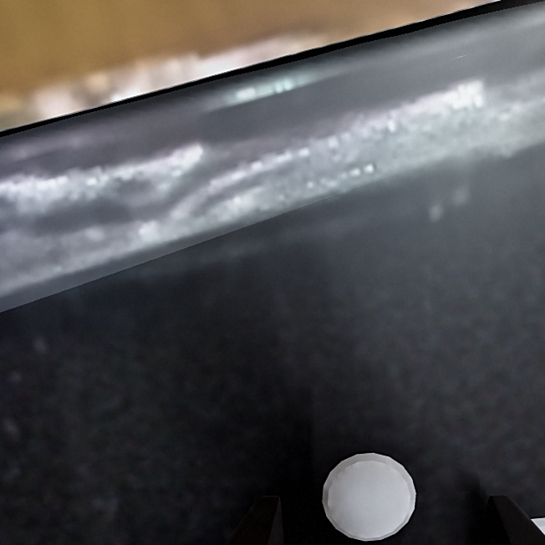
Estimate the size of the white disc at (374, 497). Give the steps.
True size ≈ 1.6 cm
Endpoints: (322, 492), (415, 501)
Size in the image = √((415 − 322)² + (501 − 492)²) = 93 px
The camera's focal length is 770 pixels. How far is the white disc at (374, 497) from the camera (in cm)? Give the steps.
Depth = focal length × true size ÷ size in the image = 770 × 1.6 ÷ 93 = 13.2 cm
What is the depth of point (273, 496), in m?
0.111
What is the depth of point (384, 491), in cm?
12.9
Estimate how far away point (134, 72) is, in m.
0.111
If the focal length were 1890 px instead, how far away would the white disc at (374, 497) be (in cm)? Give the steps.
Depth = focal length × true size ÷ size in the image = 1890 × 1.6 ÷ 93 = 32.5 cm
